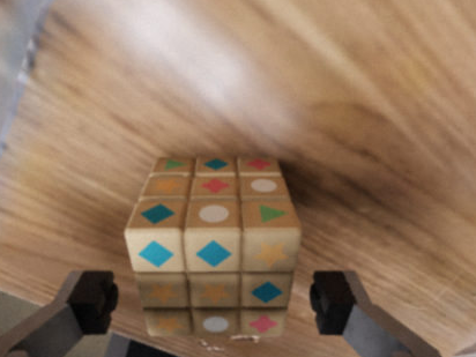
- fingertip-to-spot at (228, 161) distance: 5.2 cm
- forward reach from the gripper tips to the spot at (5, 9): 4.5 cm
- the spot at (292, 132) lateral side vs the fingertips: Right
